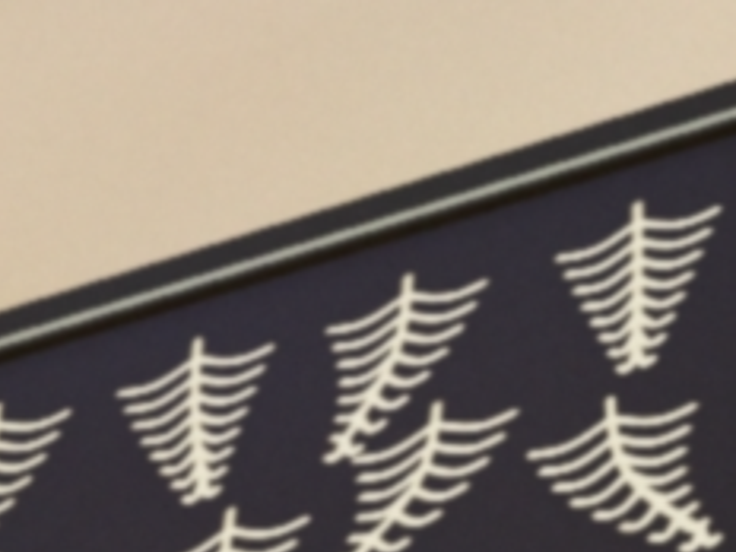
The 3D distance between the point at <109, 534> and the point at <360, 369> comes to 0.10 m.
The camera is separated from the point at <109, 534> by 1.82 m.
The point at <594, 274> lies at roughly 1.81 m from the camera.
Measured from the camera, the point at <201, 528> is 1.81 m away.
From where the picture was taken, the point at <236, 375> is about 1.85 m away.
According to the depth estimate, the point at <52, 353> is 1.90 m from the camera.
